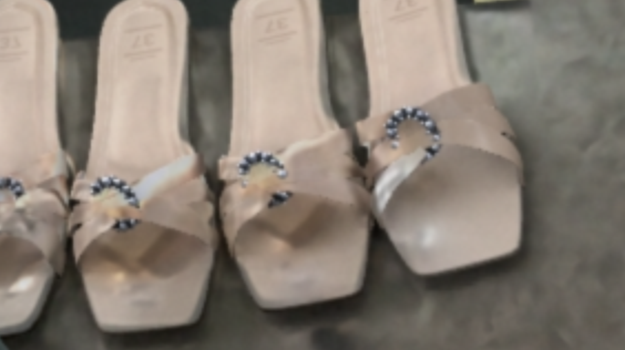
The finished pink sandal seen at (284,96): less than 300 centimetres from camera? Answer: yes
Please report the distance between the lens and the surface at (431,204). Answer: 233 centimetres
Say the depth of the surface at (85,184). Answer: 237 centimetres
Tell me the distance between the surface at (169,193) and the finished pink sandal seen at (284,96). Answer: 10 centimetres
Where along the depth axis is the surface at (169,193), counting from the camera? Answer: 236 centimetres
